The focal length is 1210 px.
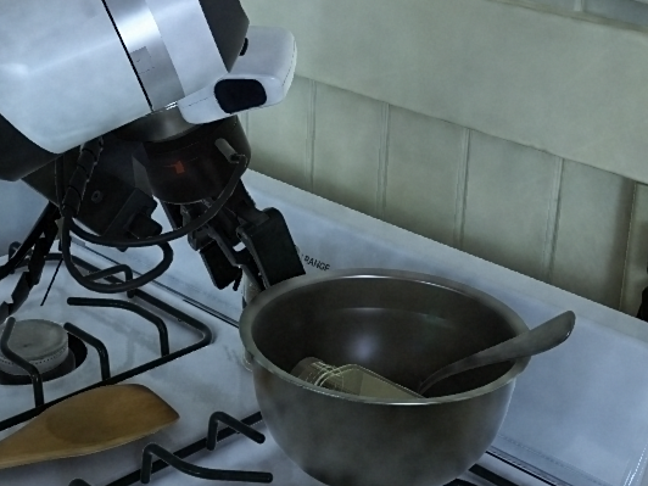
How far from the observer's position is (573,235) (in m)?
0.896

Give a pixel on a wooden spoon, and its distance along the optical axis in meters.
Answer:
(90, 412), 0.829 meters

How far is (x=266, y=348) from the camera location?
30.54 inches

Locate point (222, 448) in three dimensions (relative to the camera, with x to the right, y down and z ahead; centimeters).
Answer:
(-7.0, 14.2, 84.2)

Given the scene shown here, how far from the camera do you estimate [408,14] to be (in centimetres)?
91.9

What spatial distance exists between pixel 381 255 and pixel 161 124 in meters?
0.227

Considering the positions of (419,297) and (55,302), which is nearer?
(419,297)

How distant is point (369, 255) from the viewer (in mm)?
913

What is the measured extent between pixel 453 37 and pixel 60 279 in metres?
0.436

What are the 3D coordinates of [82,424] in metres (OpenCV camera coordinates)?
(-0.162, 0.122, 0.815)

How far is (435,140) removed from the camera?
96.2cm

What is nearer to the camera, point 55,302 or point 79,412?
point 79,412

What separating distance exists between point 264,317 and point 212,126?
0.128m

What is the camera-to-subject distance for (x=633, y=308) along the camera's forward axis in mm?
868

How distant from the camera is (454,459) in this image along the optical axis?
696mm

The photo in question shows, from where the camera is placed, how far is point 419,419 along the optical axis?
669mm

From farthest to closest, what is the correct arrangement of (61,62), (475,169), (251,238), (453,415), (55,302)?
1. (55,302)
2. (475,169)
3. (251,238)
4. (453,415)
5. (61,62)

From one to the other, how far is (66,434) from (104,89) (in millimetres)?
276
